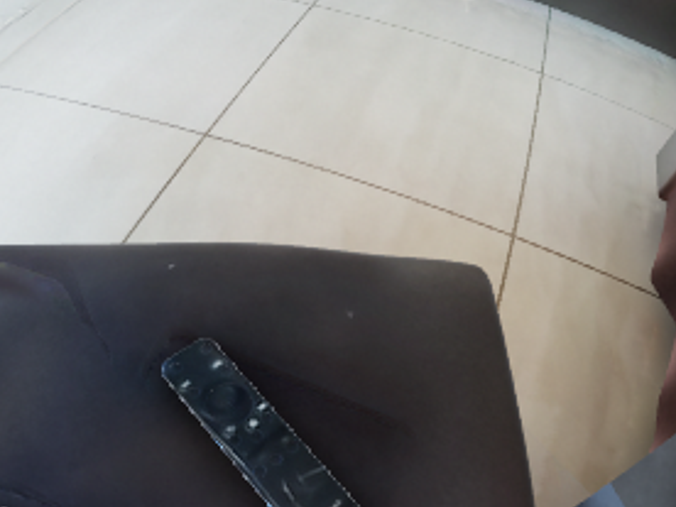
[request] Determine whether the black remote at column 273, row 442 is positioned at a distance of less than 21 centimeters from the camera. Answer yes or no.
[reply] No
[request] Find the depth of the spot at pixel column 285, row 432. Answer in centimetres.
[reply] 31 centimeters
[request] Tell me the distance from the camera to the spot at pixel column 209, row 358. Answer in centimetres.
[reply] 33 centimeters
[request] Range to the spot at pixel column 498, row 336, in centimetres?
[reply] 41 centimeters
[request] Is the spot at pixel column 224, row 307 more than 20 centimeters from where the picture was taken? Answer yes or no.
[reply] Yes
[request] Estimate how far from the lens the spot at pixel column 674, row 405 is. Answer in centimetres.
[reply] 77 centimeters
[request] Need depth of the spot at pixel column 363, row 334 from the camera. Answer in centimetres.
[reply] 38 centimeters
